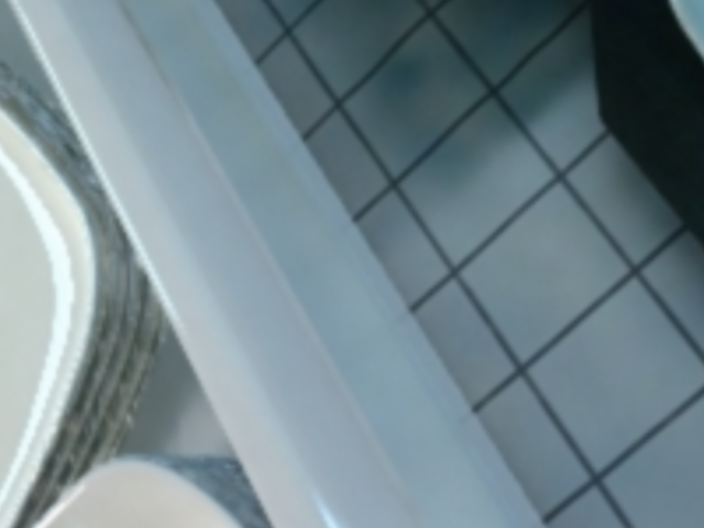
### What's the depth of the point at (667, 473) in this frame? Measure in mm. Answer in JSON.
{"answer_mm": 313}

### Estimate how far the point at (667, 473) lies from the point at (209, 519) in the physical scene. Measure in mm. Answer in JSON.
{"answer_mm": 129}

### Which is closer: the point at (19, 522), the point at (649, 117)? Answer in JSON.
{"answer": "point at (649, 117)"}

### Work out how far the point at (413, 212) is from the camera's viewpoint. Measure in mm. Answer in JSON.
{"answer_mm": 369}

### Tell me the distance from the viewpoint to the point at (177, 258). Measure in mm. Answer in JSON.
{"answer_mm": 220}

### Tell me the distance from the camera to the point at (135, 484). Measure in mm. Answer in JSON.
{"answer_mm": 323}

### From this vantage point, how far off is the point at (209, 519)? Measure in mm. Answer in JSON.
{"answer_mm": 309}

